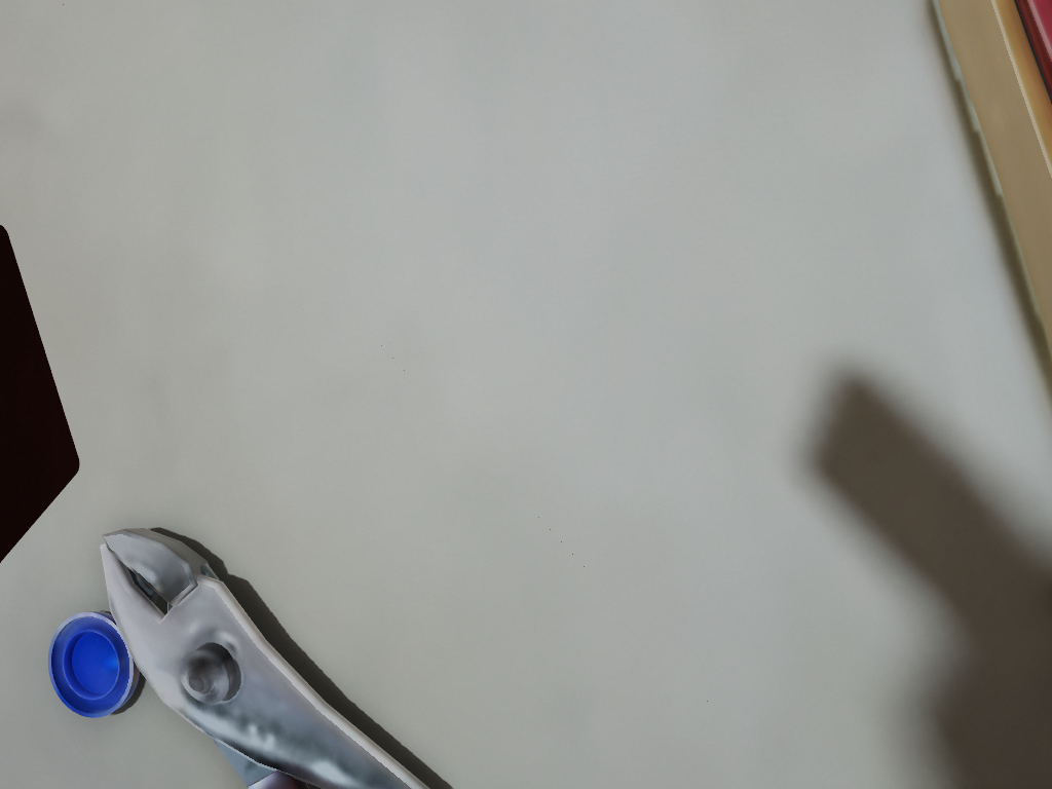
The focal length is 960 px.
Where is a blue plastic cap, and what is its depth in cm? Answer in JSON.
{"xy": [91, 677], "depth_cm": 27.7}
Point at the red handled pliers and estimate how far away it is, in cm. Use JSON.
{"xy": [269, 740], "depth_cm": 24.9}
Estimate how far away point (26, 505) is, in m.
0.078
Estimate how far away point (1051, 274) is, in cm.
18.1
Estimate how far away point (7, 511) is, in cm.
7.6
